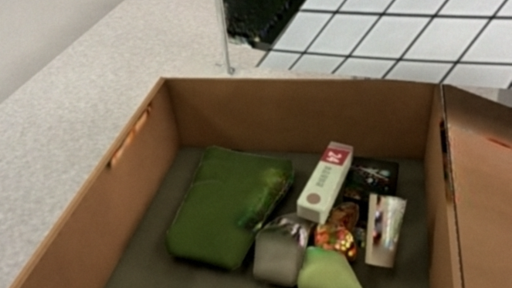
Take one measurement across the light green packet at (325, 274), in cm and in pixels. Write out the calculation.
Physical size ≈ 6.3 cm
Edge pixels: (301, 269), (358, 281)
Size in the image = √((358 - 301)² + (281 - 269)²) = 58 px
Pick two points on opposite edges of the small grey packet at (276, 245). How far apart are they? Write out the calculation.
Physical size ≈ 6.3 cm
Edge pixels: (255, 238), (303, 255)
Size in the image = √((303 - 255)² + (255 - 238)²) = 51 px
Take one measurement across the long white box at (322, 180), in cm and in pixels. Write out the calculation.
Physical size ≈ 4.2 cm
Edge pixels: (311, 175), (340, 188)
Size in the image = √((340 - 311)² + (188 - 175)²) = 32 px
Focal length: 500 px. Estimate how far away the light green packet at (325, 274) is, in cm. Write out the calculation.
Distance = focal length × physical size / size in the image = 500 × 6.3 / 58 = 54.3 cm
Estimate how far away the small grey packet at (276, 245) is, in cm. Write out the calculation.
Distance = focal length × physical size / size in the image = 500 × 6.3 / 51 = 61.8 cm
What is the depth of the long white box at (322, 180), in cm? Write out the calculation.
Distance = focal length × physical size / size in the image = 500 × 4.2 / 32 = 65.6 cm
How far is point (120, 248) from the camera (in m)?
0.676
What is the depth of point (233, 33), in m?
1.586
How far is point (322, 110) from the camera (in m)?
0.737
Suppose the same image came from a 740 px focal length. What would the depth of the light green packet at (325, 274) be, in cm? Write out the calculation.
Distance = focal length × physical size / size in the image = 740 × 6.3 / 58 = 80.4 cm
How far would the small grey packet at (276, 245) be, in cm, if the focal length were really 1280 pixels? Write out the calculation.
Distance = focal length × physical size / size in the image = 1280 × 6.3 / 51 = 158.1 cm
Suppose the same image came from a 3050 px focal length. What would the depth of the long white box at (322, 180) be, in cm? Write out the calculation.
Distance = focal length × physical size / size in the image = 3050 × 4.2 / 32 = 400.3 cm
